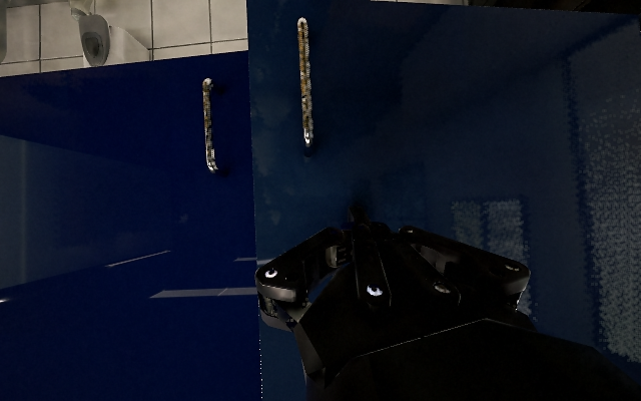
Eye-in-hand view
end effector to the surface at (138, 314) axial: 1.7 cm
end effector to the surface at (53, 99) axial: 12.5 cm
end effector to the surface at (58, 206) axial: 7.3 cm
